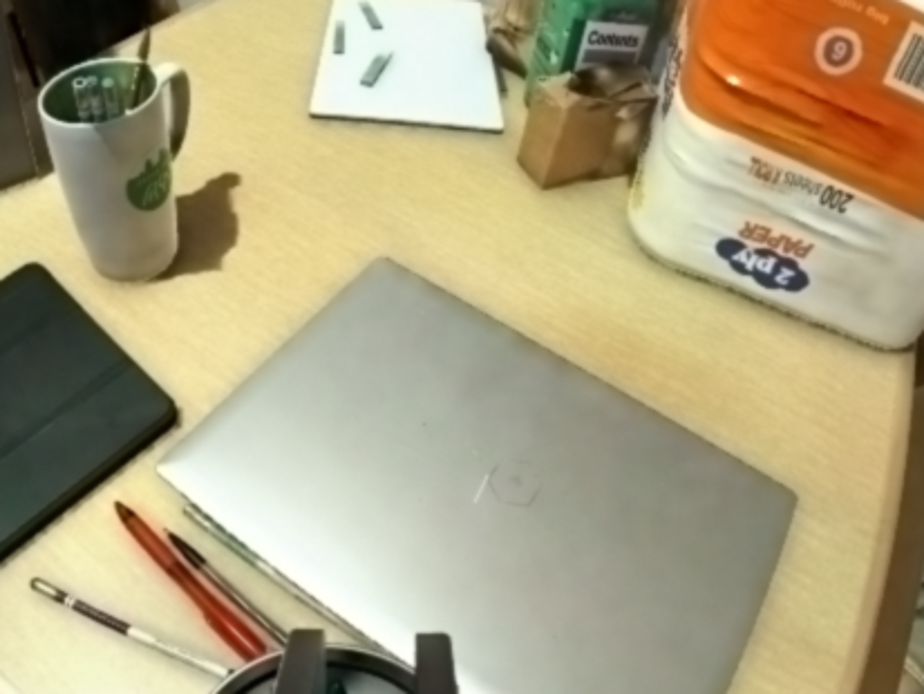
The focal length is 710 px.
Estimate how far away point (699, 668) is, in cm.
32.2
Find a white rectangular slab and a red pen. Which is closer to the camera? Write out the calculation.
White rectangular slab: pixel (441, 41), depth ~ 78.5 cm
Red pen: pixel (236, 641), depth ~ 33.4 cm
Compare the depths: 33.4 < 78.5
Closer: red pen
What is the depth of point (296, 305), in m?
0.51
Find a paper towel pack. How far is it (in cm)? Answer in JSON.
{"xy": [822, 153], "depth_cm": 43.3}
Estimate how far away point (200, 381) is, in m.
0.46
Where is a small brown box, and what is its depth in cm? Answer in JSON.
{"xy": [558, 130], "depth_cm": 57.3}
